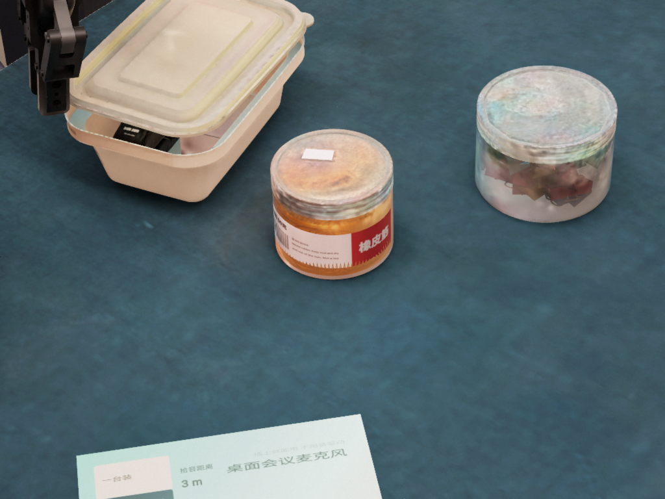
For the surface at (222, 455) and the surface at (244, 37), whose distance to the camera is larger?
From the camera's viewpoint, the farther of the surface at (222, 455) and the surface at (244, 37) is the surface at (244, 37).
Estimate the distance from the camera to the surface at (222, 0). Give it in m.
From the lens, the surface at (222, 0) is about 1.39 m away.
Need depth of the surface at (46, 18) from the camera. Give it in m.
The surface at (46, 18) appears at a camera distance of 1.22 m.
What's the 3D distance the surface at (119, 78) to the surface at (43, 48)? Give it in m.
The real-world distance between the surface at (119, 78) and the surface at (43, 48) is approximately 0.08 m.
